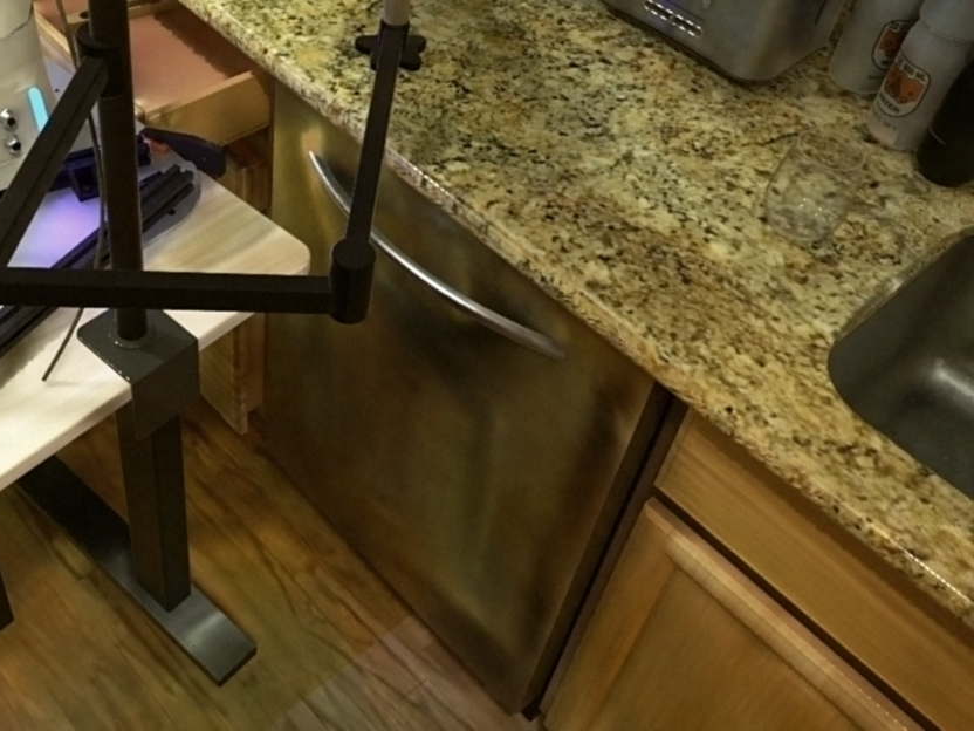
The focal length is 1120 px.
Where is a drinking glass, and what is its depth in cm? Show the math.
Position in the image: (827, 197)
Edge pixels: (787, 238), (840, 133)
Apparent size = sqrt((840 - 787)^2 + (238 - 133)^2) = 118 px
Real size ≈ 11.7 cm
Depth = focal length * real size / apparent size = 1120 * 11.7 / 118 = 111.1 cm
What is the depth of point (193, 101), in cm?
137.9
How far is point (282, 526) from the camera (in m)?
1.90
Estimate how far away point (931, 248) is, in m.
1.18
